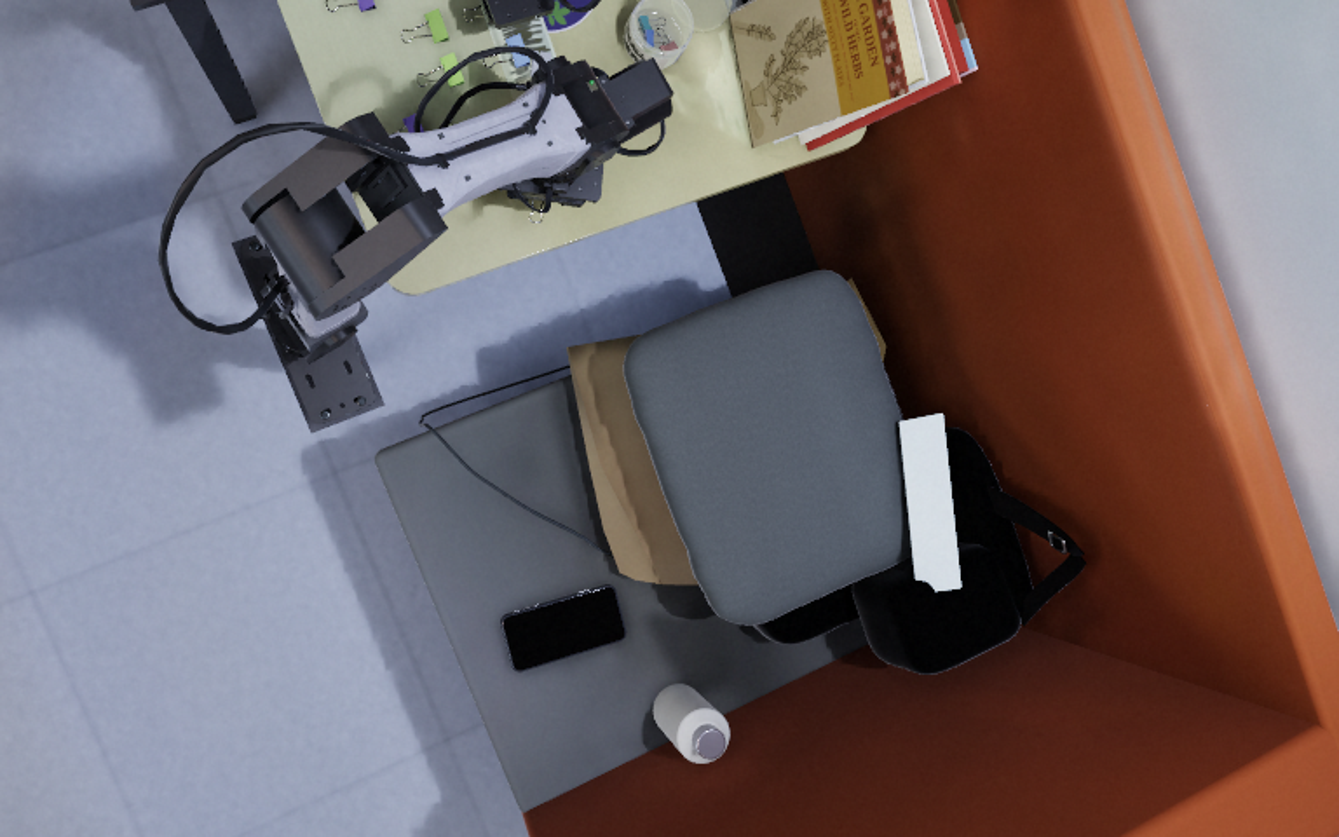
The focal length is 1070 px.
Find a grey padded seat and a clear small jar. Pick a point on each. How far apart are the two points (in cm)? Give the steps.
Grey padded seat: at (743, 438), depth ≈ 129.7 cm
Clear small jar: at (673, 23), depth ≈ 121.9 cm
Offset across the image ≈ 48.4 cm
Depth offset = 129.7 - 121.9 = 7.8 cm
Total distance = sqrt(offset across the image^2 + depth offset^2) = sqrt(48.4^2 + 7.8^2) = 49.0 cm
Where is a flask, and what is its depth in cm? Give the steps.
Position in the image: (691, 724)
Opposite edges: (671, 742), (709, 704)
Span in pixels = sqrt((709 - 671)^2 + (742 - 704)^2) = 54 px
True span ≈ 7.0 cm
Distance = focal length * true span / span in pixels = 1070 * 7.0 / 54 = 138.7 cm
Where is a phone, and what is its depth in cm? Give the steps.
Position in the image: (586, 616)
Opposite edges: (505, 644), (620, 611)
Span in pixels = sqrt((620 - 505)^2 + (644 - 611)^2) = 120 px
True span ≈ 16.3 cm
Distance = focal length * true span / span in pixels = 1070 * 16.3 / 120 = 145.3 cm
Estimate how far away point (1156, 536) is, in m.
1.08
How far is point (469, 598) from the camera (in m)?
1.45
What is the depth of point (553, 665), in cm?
147.5
